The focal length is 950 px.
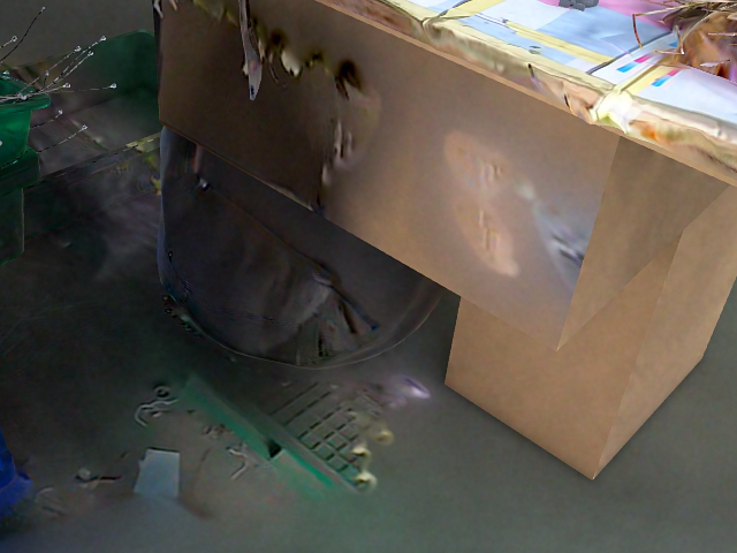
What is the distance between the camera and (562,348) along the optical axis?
1.161 m

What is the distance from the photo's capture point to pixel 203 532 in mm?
1117

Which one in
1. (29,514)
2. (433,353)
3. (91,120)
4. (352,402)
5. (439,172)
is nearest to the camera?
(439,172)

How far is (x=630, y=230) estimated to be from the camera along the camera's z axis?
2.635 feet

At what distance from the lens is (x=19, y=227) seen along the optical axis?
928 mm

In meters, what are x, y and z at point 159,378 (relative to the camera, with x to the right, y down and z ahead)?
(-0.288, 0.140, 1.303)

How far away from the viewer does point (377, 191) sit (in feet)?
2.796

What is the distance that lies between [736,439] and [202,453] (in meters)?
0.720

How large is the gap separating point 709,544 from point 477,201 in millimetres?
639

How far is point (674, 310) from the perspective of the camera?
1.123 m

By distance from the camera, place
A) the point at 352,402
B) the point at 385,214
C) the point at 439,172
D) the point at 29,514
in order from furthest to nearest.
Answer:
the point at 352,402 > the point at 29,514 > the point at 385,214 > the point at 439,172

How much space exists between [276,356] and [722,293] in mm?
612

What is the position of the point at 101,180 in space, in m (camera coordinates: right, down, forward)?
(-0.436, -0.157, 1.547)

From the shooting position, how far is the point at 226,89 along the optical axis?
925 mm

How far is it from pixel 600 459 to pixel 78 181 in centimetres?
90.0

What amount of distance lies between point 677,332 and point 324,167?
0.559 meters

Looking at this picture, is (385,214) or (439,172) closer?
(439,172)

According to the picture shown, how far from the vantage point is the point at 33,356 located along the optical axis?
1.315 m

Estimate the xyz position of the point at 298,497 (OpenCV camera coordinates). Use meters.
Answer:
(-0.086, 0.271, 1.169)

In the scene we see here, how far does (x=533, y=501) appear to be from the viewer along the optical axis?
3.921 feet

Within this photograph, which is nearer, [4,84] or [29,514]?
[4,84]

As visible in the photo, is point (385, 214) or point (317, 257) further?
point (317, 257)

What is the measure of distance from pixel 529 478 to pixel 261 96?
621 mm
